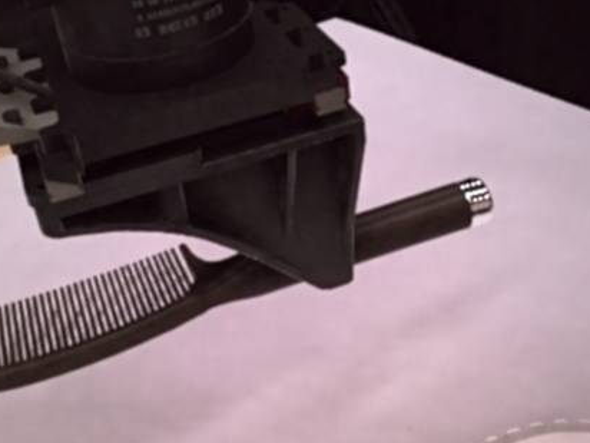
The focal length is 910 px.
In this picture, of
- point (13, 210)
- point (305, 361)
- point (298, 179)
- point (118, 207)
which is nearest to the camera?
point (118, 207)

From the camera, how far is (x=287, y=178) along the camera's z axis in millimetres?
282

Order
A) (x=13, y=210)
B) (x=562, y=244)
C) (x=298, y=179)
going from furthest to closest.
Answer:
(x=13, y=210)
(x=562, y=244)
(x=298, y=179)

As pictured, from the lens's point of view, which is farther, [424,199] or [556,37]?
[556,37]

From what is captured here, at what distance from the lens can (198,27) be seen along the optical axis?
24.5 cm

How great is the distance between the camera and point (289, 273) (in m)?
0.32

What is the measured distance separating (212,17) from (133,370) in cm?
22.7

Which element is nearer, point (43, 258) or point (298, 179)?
point (298, 179)

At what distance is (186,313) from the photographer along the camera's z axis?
314 mm

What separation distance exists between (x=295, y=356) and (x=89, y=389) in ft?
0.32

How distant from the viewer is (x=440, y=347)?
42.1cm

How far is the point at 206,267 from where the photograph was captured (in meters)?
0.33

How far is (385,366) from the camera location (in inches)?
16.32

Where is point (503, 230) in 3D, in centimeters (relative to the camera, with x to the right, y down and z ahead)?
(11.1, 0.5, 48.8)

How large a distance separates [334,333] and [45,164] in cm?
22.7

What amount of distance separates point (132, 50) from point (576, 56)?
1.38 meters

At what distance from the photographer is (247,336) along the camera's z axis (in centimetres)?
44.1

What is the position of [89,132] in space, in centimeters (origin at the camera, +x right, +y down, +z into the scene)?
(-5.4, -2.4, 24.0)

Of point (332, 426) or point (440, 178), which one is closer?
point (332, 426)

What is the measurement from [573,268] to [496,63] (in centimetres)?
140.1

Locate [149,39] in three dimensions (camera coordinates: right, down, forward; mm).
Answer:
(-39, -49, 242)

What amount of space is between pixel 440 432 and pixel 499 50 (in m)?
1.49

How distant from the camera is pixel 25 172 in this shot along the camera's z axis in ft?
0.85
